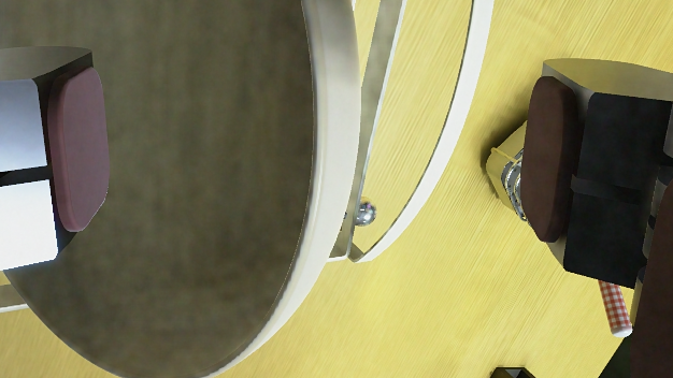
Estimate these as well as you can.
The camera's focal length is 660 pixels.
The spot at (296,334) from the white dish rack at (376,82), distance? About 26.0 centimeters
Please estimate how far the spot at (70,246) lies from the spot at (315,319). About 28.8 centimeters
What's the straight distance from the spot at (174,272) over to the spot at (485,59)? About 33.5 centimeters
